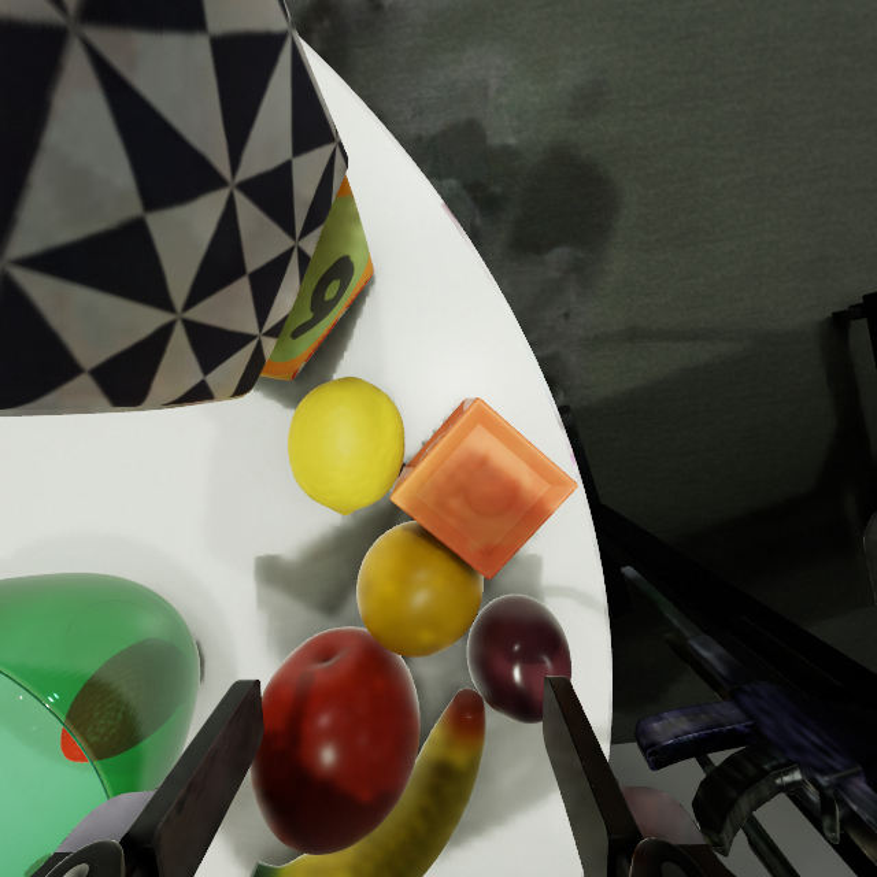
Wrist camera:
Question: To line the hand up with the orange block at (448, 483), how far left or right, and how far up or down in m?
Answer: 0.014m right / 0.059m up.

Question: Would moving the gripper 0.01m in its pointing direction leave it still before the yellow lemon at (369, 433)? Reply YES or NO.
Answer: YES.

Question: What side-to-side motion aligns the claw with the red apple in m?
Answer: 0.024m left.

Question: side-to-side offset of the dark purple plum at (530, 643) from fingertips
Answer in m.
Answer: 0.053m right.

Question: Which way is the yellow lemon at (369, 433), left or right of the gripper jaws?
Answer: Left.

